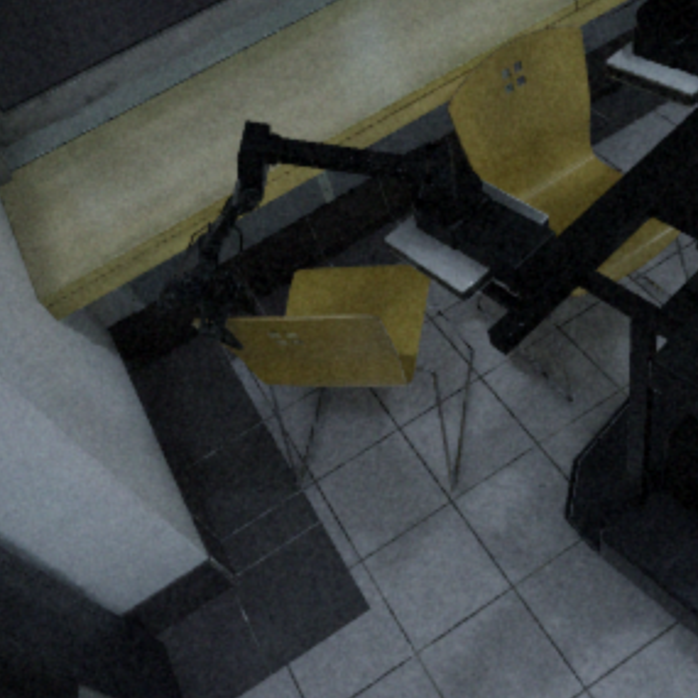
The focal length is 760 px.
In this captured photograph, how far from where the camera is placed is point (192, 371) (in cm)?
270.0

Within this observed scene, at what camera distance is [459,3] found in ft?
7.44

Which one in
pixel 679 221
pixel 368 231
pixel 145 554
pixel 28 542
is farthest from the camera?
pixel 368 231

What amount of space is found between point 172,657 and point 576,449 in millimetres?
1250

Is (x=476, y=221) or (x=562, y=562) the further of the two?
(x=562, y=562)

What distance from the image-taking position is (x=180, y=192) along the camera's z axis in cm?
208.2

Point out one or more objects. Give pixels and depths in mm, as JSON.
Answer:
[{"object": "wooden chair", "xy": [368, 319], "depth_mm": 1552}]

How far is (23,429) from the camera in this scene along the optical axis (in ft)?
4.84

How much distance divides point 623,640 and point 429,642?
1.570 ft

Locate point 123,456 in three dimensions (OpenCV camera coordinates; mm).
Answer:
(-525, 254, 1840)

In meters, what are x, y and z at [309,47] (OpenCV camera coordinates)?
(-0.113, -0.905, 2.337)

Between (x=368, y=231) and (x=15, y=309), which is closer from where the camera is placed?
(x=15, y=309)

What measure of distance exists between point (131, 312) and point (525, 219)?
178.4 cm

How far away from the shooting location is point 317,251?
286.6 cm

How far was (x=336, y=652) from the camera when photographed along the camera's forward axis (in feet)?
6.49

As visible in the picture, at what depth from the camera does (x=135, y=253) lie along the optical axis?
2.01 meters

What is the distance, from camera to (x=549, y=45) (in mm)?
1939

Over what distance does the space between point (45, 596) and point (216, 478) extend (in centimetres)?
80.9
